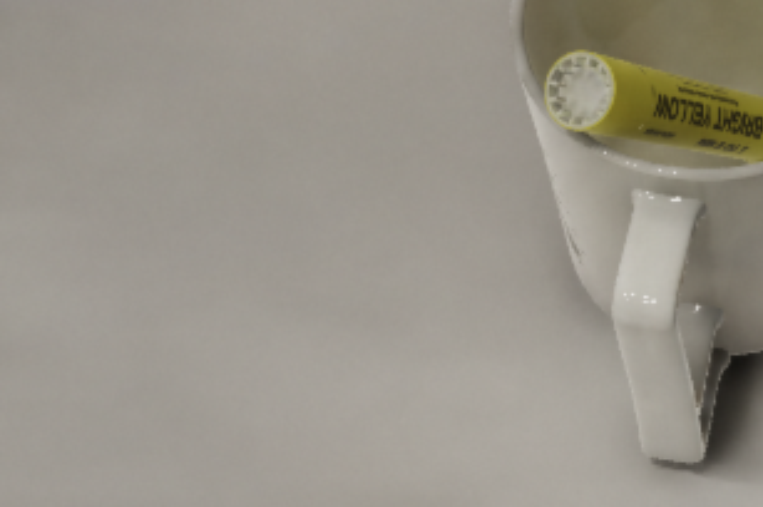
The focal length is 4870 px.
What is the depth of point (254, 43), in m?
1.253
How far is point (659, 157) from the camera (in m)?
1.215
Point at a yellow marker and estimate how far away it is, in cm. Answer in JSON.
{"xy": [652, 110], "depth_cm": 112.3}
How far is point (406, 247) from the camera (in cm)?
121.2
